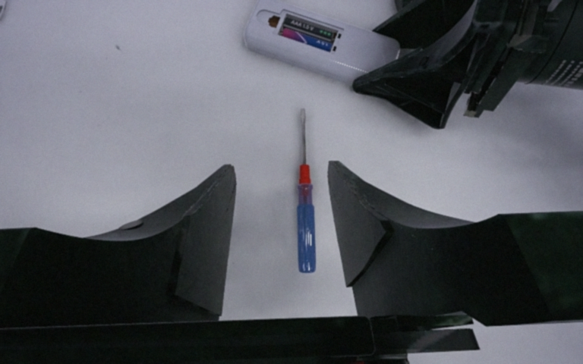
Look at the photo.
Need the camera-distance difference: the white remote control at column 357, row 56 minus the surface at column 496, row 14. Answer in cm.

I'd say 10.7 centimeters.

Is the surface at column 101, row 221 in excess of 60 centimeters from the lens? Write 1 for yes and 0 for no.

0

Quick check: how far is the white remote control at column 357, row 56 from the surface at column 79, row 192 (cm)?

They're about 25.6 centimeters apart.

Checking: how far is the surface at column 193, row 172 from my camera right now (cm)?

Its depth is about 23.4 centimeters.

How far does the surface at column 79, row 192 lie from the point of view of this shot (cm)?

About 23.0 centimeters from the camera.

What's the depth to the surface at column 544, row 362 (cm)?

Roughly 21.2 centimeters.

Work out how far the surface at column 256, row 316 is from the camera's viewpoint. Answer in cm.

Roughly 21.5 centimeters from the viewpoint.

